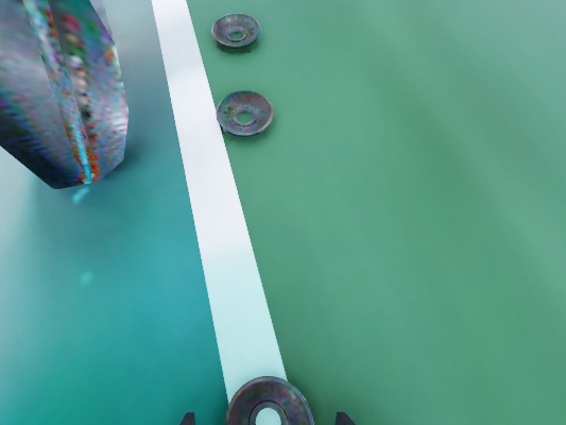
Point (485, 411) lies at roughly 129 millimetres from the camera.
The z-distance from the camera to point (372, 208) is 163 millimetres.
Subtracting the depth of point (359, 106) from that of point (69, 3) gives -121 millimetres.
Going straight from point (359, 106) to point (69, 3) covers 175 millimetres.
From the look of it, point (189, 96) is 177 millimetres from the camera.
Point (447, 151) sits 189 millimetres from the camera.
